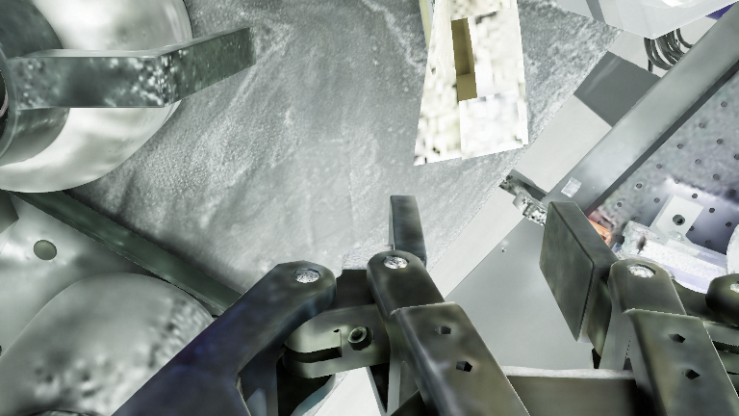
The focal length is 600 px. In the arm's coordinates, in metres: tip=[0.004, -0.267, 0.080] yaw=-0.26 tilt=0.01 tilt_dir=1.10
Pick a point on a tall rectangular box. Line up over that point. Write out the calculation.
Tall rectangular box: at (487, 74)
Spot straight below the gripper: (440, 122)
Error right in the image ≈ 0.019 m
Error up in the image ≈ 0.022 m
Image right, in the arm's axes = (cos(yaw), sin(yaw)) = (cos(-0.26), sin(-0.26)) = (0.966, -0.257)
Image up, in the arm's axes = (-sin(yaw), cos(yaw)) = (0.257, 0.966)
Move = error right · image right + error up · image up = 0.019 · (0.966, -0.257) + 0.022 · (0.257, 0.966) = (0.024, 0.016) m
New position = tip + move = (0.004, -0.267) + (0.024, 0.016) = (0.028, -0.251) m
Distance to move = √(0.024² + 0.016²) = 0.029 m
Lined up to begin with (within 0.02 m)? 0.029 ≥ 0.02, so no
